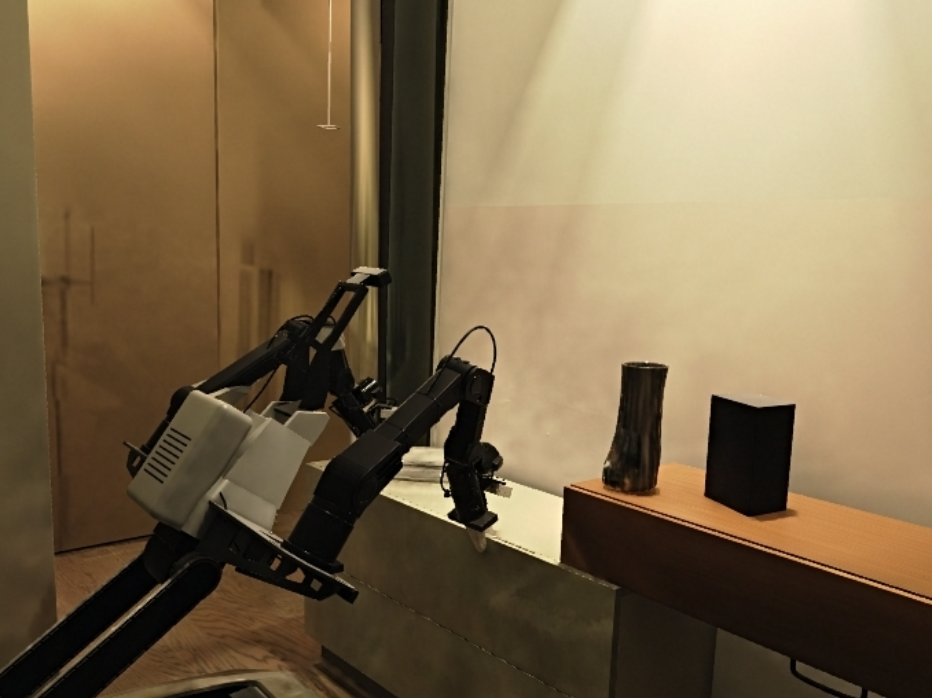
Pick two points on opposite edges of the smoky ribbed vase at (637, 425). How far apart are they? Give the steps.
Real size: about 23.9 cm
Endpoints: (627, 491), (648, 363)
Apparent size = sqrt((648 - 627)^2 + (491 - 363)^2) = 130 px
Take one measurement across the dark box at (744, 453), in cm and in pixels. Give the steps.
Real size: about 14.2 cm
Endpoints: (708, 450), (790, 457)
Apparent size = sqrt((790 - 708)^2 + (457 - 450)^2) = 82 px
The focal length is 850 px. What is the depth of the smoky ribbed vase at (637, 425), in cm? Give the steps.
Distance from the camera = focal length * real size / apparent size = 850 * 23.9 / 130 = 156.3 cm
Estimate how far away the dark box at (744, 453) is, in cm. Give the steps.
Distance from the camera = focal length * real size / apparent size = 850 * 14.2 / 82 = 147.2 cm
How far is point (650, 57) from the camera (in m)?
1.802
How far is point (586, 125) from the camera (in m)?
1.949
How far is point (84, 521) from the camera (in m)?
3.127
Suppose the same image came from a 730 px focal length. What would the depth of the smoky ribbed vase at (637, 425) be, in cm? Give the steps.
Distance from the camera = focal length * real size / apparent size = 730 * 23.9 / 130 = 134.2 cm
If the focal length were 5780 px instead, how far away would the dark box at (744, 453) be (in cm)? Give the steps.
Distance from the camera = focal length * real size / apparent size = 5780 * 14.2 / 82 = 1000.9 cm
